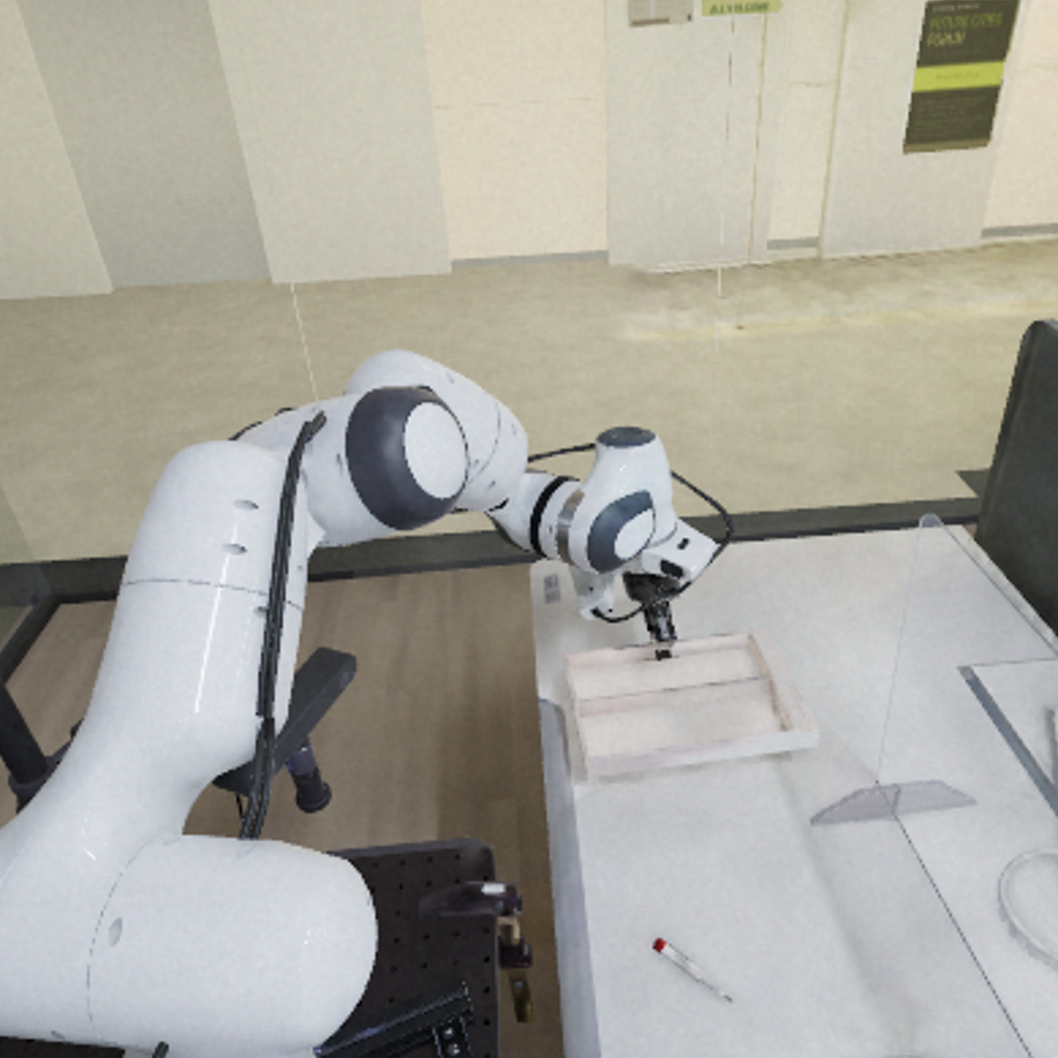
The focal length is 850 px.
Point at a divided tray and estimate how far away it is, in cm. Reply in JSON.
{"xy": [667, 727], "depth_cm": 108.5}
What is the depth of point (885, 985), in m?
0.834
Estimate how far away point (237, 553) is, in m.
0.514
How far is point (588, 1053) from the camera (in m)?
0.797
